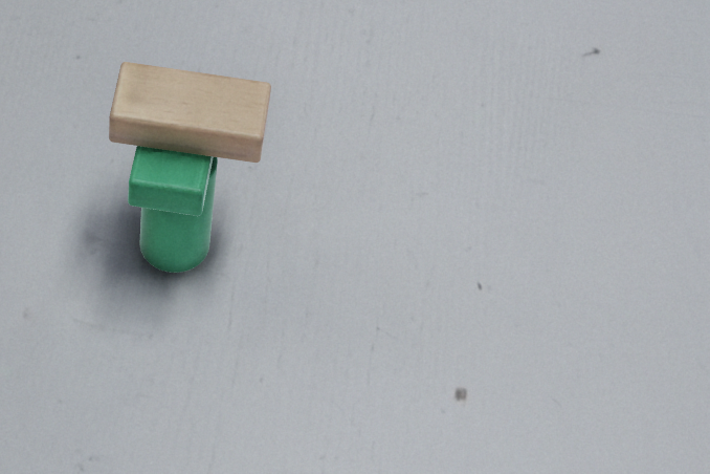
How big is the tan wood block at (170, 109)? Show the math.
Physical span ≈ 6.1 cm
Edges: (113, 101), (265, 123)
Span in the image = sqrt((265 - 113)^2 + (123 - 101)^2) = 154 px
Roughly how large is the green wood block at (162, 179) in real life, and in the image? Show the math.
Physical span ≈ 3.1 cm
Edges: (129, 174), (207, 186)
Span in the image = sqrt((207 - 129)^2 + (186 - 174)^2) = 79 px
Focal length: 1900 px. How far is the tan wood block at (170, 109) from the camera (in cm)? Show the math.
Depth = focal length * physical span / span in the image = 1900 * 6.1 / 154 = 75.3 cm
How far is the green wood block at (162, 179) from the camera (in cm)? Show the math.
Depth = focal length * physical span / span in the image = 1900 * 3.1 / 79 = 74.6 cm
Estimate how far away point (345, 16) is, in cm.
92.0
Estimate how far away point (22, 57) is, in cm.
88.5
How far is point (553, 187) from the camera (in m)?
0.87
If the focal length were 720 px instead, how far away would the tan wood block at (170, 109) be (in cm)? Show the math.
Depth = focal length * physical span / span in the image = 720 * 6.1 / 154 = 28.5 cm
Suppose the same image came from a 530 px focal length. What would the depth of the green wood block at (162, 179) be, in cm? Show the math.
Depth = focal length * physical span / span in the image = 530 * 3.1 / 79 = 20.8 cm
